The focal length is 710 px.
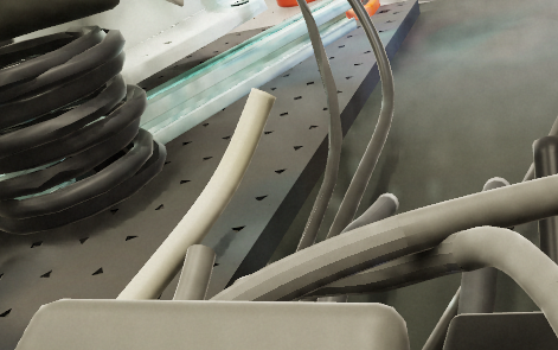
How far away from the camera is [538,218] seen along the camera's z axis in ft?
0.44

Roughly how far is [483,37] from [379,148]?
219 millimetres

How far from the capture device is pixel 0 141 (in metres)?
0.30

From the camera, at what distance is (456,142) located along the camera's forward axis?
0.33 meters

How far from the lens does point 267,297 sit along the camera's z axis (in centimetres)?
13.1

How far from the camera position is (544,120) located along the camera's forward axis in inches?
12.94

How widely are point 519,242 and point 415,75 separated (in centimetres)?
34.9

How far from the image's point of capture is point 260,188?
31.8 cm

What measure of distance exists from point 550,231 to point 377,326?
0.12 m

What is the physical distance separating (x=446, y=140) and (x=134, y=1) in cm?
19.5

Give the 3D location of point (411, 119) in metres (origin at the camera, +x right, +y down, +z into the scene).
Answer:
(0.072, -0.030, 0.376)

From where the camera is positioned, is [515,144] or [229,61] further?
[229,61]

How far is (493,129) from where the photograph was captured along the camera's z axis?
13.19 inches

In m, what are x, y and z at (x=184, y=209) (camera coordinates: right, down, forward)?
(-0.041, 0.015, 0.320)

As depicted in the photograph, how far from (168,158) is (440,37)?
0.759 ft

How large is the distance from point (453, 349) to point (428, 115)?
0.782 feet

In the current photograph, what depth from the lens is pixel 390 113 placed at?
1.080 feet

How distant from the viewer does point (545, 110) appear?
1.110 ft

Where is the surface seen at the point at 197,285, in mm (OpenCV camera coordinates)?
(-21, 29, 193)
